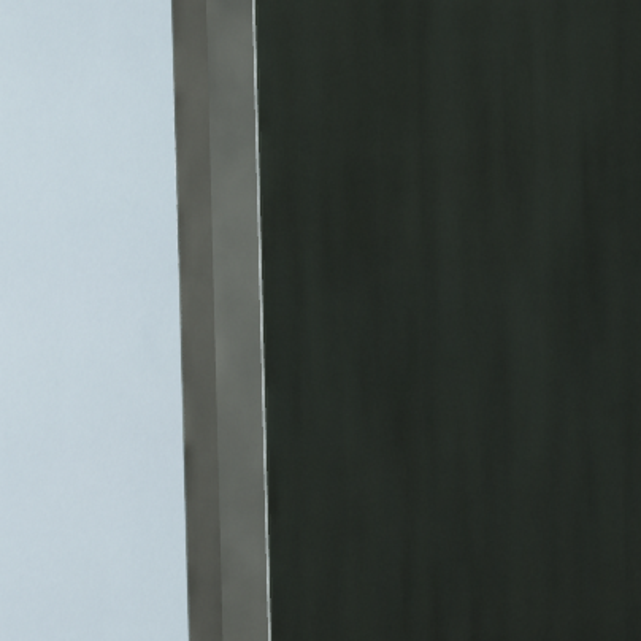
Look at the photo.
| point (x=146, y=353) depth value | 176.8 centimetres. |
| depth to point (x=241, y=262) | 41.1 centimetres. |
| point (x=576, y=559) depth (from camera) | 17.9 centimetres. |
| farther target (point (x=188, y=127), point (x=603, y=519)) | Point (x=188, y=127). |
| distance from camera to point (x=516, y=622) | 18.0 centimetres. |
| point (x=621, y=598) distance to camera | 17.9 centimetres. |
